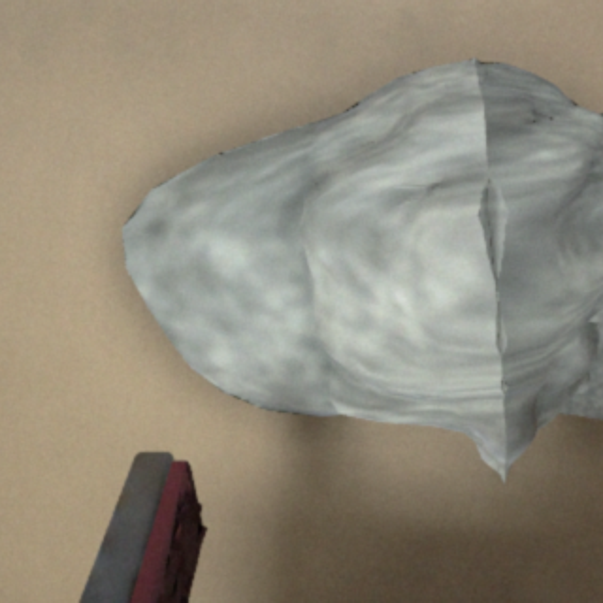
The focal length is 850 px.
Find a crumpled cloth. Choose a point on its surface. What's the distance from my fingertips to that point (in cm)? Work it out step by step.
Where the fingertips would meet: at (493, 495), depth ~ 12.5 cm
Crumpled cloth: at (423, 245), depth ~ 14.2 cm
Forward = object depth - fingertip depth = 14.2 - 12.5 = 1.7 cm
Right of the fingertips ~ -1.0 cm
Down from the fingertips ~ -3.8 cm
Straight-line distance = sqrt(forward**2 + right**2 + down**2) = sqrt(1.7**2 + (-1.0)**2 + (-3.8)**2) = 4.3 cm
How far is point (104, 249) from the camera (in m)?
0.182
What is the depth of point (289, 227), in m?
0.167
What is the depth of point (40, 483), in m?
0.190
